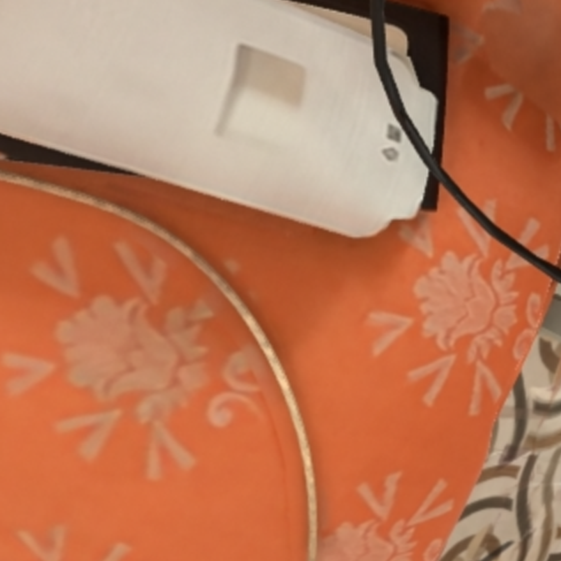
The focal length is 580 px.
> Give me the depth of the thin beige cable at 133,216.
22.2 cm
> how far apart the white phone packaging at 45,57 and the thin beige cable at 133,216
7.1 cm
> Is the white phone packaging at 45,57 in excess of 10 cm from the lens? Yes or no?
yes
